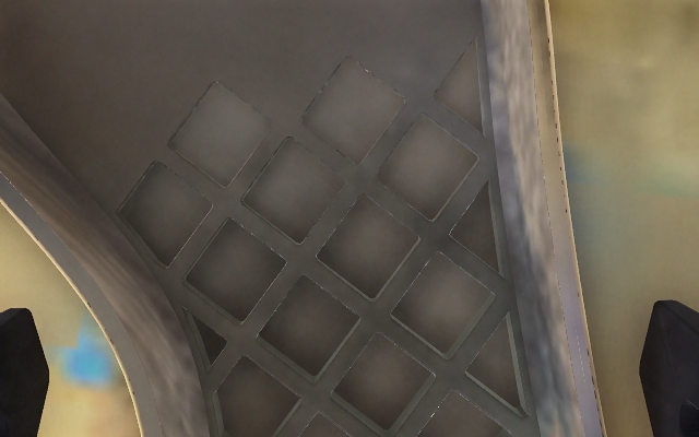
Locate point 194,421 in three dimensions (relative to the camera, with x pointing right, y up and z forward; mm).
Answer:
(-24, -31, 123)

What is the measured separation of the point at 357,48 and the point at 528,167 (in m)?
0.033

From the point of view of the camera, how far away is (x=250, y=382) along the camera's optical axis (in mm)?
128

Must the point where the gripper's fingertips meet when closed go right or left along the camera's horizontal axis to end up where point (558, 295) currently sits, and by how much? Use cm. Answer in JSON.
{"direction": "right", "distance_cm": 3.1}

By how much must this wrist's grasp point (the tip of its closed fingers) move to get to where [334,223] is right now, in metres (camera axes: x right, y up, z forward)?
(-0.001, 0.017, 0.006)

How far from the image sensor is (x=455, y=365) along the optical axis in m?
0.123

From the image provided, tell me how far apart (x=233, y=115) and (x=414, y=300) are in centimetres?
4.1

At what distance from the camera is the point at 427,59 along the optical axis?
0.409 feet

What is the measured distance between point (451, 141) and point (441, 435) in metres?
0.047

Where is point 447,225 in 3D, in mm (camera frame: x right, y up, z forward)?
(15, -1, 123)

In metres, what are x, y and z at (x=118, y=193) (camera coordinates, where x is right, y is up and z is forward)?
(-0.036, 0.004, 0.125)

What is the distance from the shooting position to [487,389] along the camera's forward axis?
0.412 feet

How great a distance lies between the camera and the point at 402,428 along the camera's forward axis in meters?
0.123

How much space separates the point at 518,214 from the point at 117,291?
0.061m

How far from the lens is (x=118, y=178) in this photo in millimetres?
125

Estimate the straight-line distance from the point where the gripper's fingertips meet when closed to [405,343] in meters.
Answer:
0.011

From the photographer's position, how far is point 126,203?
127 millimetres

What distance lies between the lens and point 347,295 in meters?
0.124

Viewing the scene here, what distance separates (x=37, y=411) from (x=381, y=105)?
69 millimetres

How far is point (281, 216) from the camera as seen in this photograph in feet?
0.416
